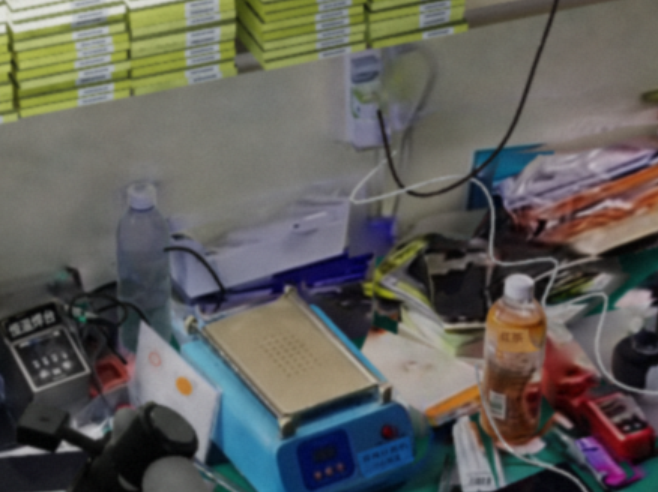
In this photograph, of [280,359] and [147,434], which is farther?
[280,359]

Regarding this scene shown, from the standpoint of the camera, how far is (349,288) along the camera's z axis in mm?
3166

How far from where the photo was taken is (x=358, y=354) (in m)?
3.03

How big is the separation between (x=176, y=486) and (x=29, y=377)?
0.65 m

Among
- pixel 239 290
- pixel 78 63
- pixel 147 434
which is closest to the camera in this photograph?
pixel 147 434

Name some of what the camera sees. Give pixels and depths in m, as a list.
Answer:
- blue screen separator machine [305, 404]: 2.928 m

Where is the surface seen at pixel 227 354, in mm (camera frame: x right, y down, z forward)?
(-113, 121, 2999)

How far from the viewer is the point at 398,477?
299.7 cm

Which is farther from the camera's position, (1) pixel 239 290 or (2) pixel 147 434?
(1) pixel 239 290

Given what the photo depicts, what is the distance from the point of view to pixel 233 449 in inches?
117.35

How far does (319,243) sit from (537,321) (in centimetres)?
32.8

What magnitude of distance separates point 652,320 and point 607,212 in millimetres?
151

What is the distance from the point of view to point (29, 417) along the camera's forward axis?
101.16 inches

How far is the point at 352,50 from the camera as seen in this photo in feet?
9.75

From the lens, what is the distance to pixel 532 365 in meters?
2.99

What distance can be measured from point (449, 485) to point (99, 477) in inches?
21.90

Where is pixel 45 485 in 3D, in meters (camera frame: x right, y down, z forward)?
(-0.311, 0.263, 2.955)

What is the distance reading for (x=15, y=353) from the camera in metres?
3.01
